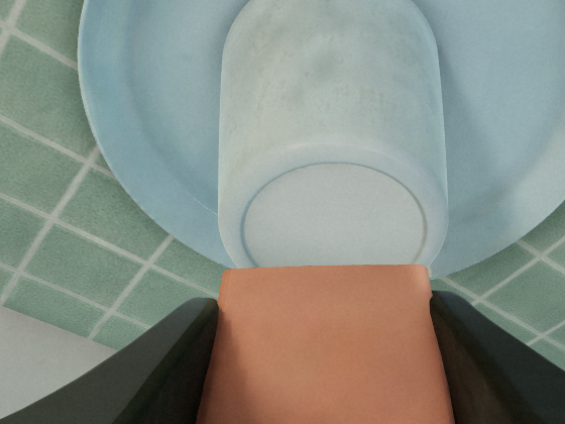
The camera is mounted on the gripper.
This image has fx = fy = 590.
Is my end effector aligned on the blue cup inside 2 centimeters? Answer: No.
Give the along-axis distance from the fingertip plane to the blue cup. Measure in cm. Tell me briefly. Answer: Approximately 5.4 centimeters.
